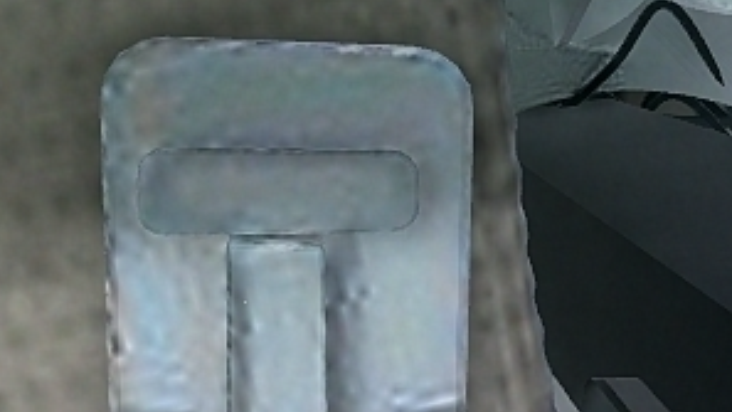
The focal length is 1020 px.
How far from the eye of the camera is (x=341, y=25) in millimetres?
186

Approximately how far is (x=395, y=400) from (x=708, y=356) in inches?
9.40

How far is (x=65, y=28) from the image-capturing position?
18.2 cm

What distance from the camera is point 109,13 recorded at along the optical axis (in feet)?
0.60

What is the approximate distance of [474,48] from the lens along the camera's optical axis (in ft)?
0.62

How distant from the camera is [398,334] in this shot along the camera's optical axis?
18.9cm

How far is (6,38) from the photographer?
0.596 ft

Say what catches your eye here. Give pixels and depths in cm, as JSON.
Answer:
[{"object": "light grey rectangular slab", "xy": [324, 260], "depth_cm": 18.1}]

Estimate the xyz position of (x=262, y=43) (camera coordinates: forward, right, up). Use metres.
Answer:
(0.178, -0.018, 0.029)

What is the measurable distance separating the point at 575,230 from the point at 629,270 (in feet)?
0.30

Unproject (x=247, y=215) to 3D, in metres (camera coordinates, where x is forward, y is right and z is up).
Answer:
(0.179, -0.021, -0.002)

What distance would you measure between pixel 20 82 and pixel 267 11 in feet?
0.15

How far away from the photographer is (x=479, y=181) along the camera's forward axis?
0.19m

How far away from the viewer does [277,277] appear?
0.18m

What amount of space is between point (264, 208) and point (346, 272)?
2.0 cm
